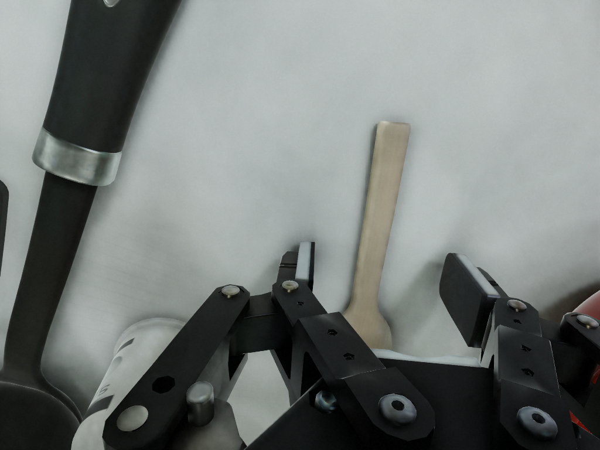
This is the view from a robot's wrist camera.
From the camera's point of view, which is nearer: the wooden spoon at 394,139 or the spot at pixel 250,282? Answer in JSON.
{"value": "wooden spoon at 394,139"}
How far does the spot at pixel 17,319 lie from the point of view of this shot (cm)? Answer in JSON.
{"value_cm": 13.8}
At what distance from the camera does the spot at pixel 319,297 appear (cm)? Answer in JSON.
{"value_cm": 17.6}
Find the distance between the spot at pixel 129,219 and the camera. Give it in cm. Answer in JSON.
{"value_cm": 15.8}
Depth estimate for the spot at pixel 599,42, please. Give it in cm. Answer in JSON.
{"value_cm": 14.0}
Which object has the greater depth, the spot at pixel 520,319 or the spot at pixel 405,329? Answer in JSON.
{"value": "spot at pixel 405,329"}
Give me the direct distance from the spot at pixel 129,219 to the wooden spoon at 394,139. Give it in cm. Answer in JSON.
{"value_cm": 11.3}
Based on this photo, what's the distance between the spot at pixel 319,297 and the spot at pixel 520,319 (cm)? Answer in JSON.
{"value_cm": 8.5}
